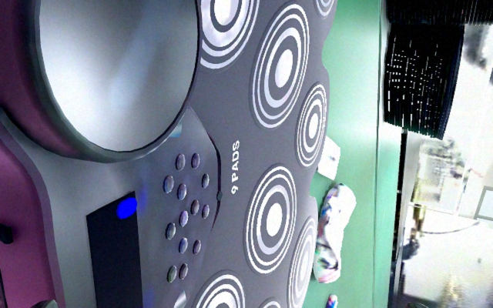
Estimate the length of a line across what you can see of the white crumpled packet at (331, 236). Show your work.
True size ≈ 14.4 cm
Edge pixels: (321, 283), (343, 183)
Size in the image = √((343 − 321)² + (283 − 183)²) = 102 px
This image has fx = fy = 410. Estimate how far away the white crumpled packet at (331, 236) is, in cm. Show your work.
Distance from the camera = focal length × true size / size in the image = 410 × 14.4 / 102 = 57.9 cm
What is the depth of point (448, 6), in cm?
67.2
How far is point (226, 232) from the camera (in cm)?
27.8
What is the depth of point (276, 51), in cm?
27.5
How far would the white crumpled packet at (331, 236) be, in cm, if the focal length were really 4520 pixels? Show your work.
Distance from the camera = focal length × true size / size in the image = 4520 × 14.4 / 102 = 638.1 cm
